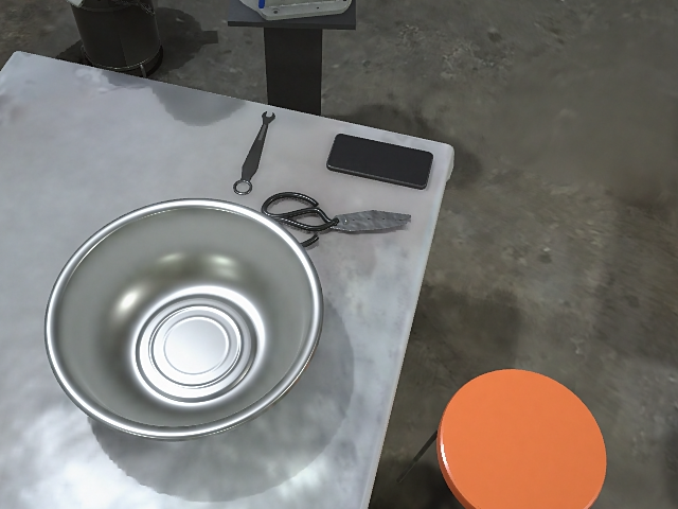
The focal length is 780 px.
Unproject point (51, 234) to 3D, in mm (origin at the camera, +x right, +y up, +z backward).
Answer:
(-434, 30, -1185)

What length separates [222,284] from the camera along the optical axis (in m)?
1.140

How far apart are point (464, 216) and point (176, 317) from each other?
2.952 feet

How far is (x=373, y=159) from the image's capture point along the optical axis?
1.273 meters

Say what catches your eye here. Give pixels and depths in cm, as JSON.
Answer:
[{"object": "orange stool", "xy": [536, 454], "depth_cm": 115.8}, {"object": "black-handled scissors", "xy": [378, 217], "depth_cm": 121.2}, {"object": "metal wrench", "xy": [253, 165], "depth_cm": 126.7}, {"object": "black phone", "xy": [341, 154], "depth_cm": 127.7}, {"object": "large steel bowl", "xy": [200, 292], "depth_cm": 113.6}]

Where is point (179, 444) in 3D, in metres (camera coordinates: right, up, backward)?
(-0.205, -0.245, -1.011)

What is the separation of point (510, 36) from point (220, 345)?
1.452 meters

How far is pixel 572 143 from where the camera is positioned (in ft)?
6.422

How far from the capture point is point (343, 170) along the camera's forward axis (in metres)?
1.260

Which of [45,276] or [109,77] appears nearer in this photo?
[45,276]

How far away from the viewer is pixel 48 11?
2.167m

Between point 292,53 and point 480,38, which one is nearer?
point 292,53

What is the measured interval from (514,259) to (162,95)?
2.808 feet

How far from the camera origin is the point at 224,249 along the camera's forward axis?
1.133 meters

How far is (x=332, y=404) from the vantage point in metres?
1.048

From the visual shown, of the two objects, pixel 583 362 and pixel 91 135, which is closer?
pixel 91 135

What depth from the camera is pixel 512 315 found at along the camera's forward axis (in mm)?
1679

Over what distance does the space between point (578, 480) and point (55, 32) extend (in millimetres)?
1751
